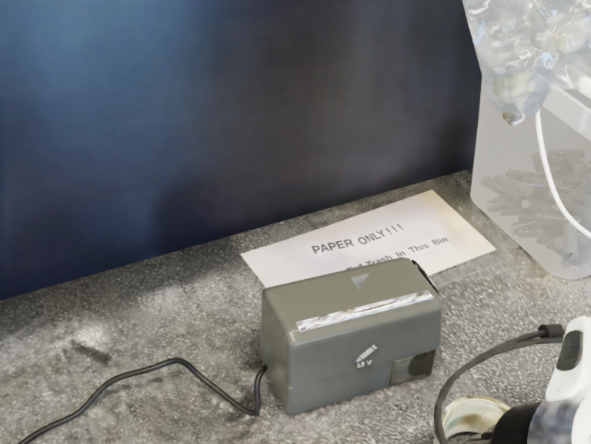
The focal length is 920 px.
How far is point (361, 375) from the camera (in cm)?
86.1
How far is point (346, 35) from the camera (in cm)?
95.6
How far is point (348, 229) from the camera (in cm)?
107.0
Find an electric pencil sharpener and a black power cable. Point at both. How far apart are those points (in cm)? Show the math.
Electric pencil sharpener: pixel (310, 342), depth ≈ 81.0 cm
Black power cable: pixel (130, 373), depth ≈ 84.6 cm
Offset across the image ≈ 16.9 cm
Depth offset = 84.6 - 81.0 = 3.6 cm
Straight-line distance = sqrt(offset across the image^2 + depth offset^2) = sqrt(16.9^2 + 3.6^2) = 17.3 cm
